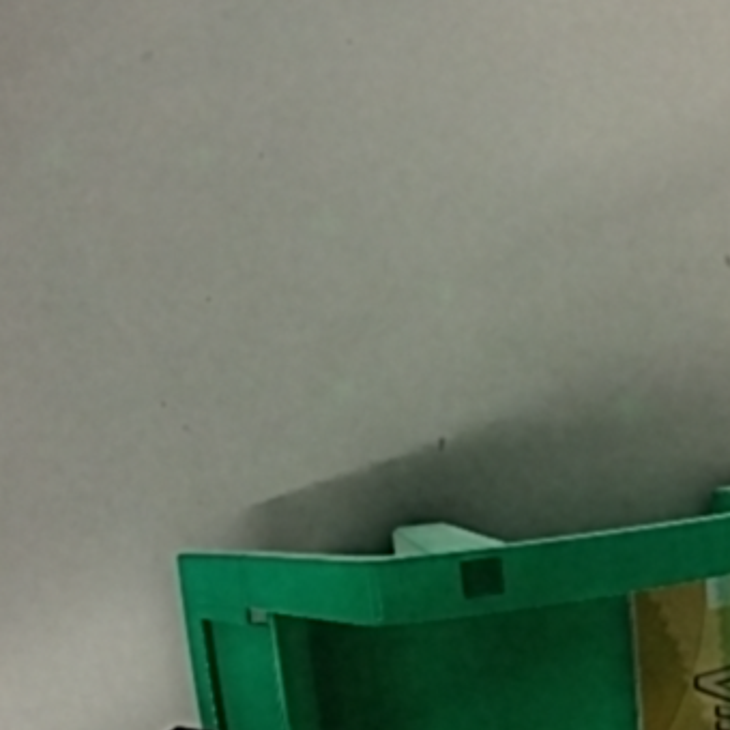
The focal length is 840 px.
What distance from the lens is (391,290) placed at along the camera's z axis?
21.8 centimetres

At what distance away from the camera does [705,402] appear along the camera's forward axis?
0.721ft

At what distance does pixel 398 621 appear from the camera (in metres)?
0.130

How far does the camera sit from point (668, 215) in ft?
0.743

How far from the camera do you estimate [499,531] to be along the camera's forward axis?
21.1 cm

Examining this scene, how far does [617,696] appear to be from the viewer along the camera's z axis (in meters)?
0.204

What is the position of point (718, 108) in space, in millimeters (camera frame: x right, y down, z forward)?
(106, -80, 233)

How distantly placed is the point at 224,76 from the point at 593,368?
13.0 cm

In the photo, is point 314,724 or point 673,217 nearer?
point 314,724

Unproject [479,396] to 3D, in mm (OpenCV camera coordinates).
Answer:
(30, 8, 216)

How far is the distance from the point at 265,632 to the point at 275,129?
13.1 centimetres

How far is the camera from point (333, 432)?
0.696 feet

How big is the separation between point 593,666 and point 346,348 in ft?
0.346

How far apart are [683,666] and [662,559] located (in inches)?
3.47

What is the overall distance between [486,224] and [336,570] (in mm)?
118

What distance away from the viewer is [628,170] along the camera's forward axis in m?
0.227

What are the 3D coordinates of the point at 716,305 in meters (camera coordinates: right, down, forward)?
(0.100, -0.017, 0.224)

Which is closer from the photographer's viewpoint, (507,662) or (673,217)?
(507,662)

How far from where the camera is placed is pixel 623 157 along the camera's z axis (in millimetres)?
228

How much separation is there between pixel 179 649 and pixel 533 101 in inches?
6.96
